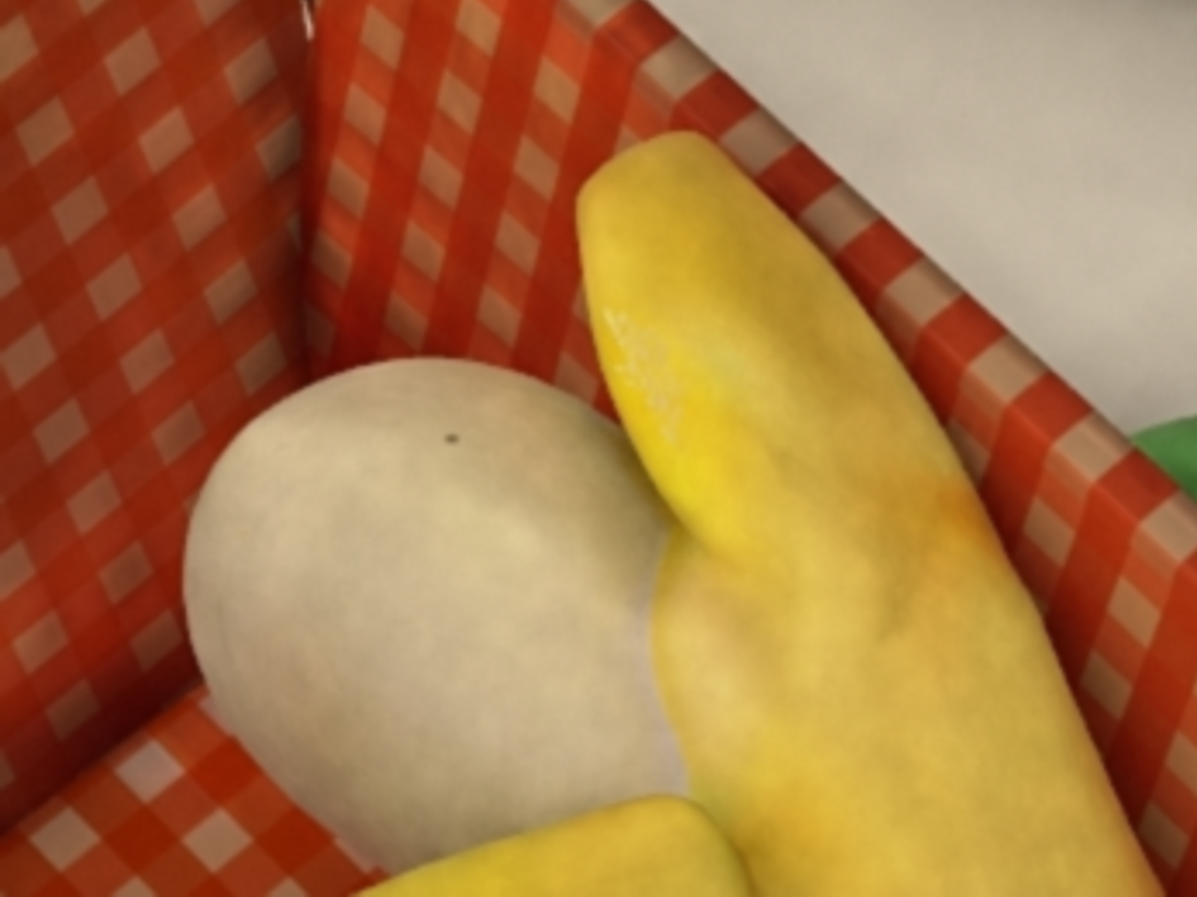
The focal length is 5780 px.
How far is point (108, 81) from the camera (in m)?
0.538
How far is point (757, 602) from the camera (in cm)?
47.8
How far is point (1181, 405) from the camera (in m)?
0.612
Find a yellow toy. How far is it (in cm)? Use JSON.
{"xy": [781, 560], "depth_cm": 47.7}
